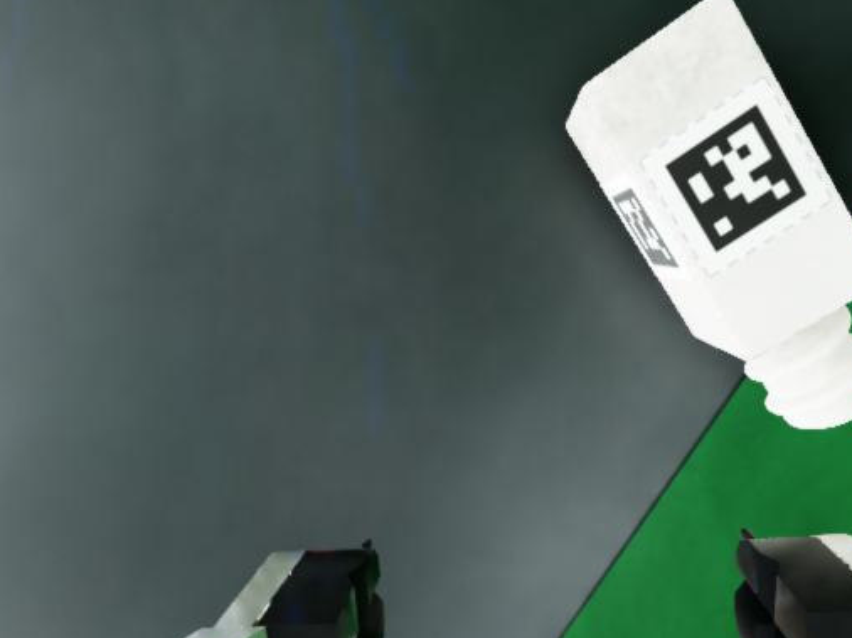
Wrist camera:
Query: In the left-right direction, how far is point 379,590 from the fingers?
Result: About 45 mm left, I think.
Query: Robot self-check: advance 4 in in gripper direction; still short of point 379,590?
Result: Nope
